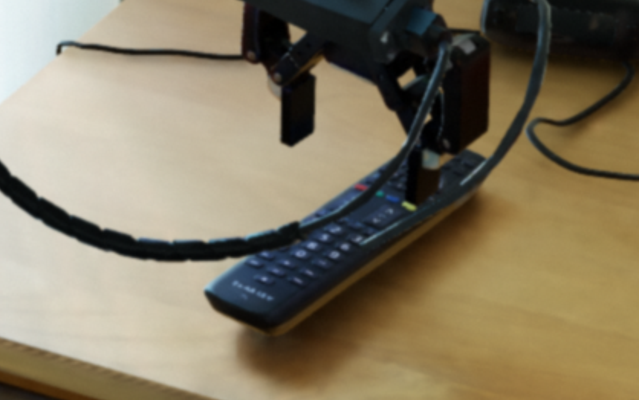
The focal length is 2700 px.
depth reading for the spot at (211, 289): 1.42 metres
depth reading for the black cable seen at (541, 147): 1.54 metres
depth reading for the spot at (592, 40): 1.67 metres
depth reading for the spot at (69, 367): 1.42 metres
